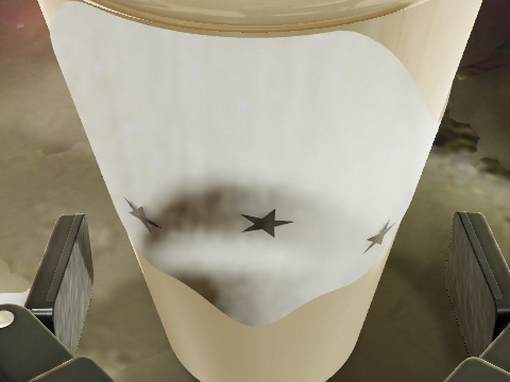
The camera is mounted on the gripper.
Left or right of the gripper: the spot at (35, 126)? left
